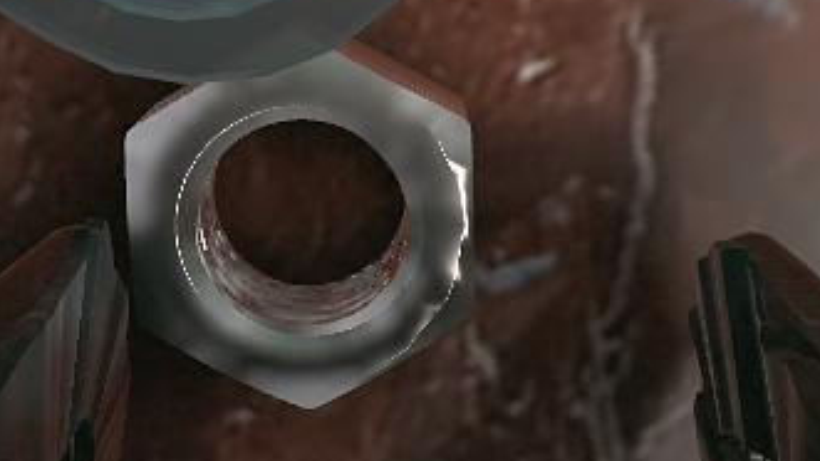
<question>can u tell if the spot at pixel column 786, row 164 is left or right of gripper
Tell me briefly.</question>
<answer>Right for the spot at pixel column 786, row 164.</answer>
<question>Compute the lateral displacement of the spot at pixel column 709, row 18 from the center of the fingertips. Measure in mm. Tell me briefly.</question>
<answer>Best guess: 22 mm right.</answer>
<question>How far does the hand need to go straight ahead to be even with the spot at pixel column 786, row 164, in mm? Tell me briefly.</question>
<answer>Roughly 11 mm ahead of the tips.</answer>
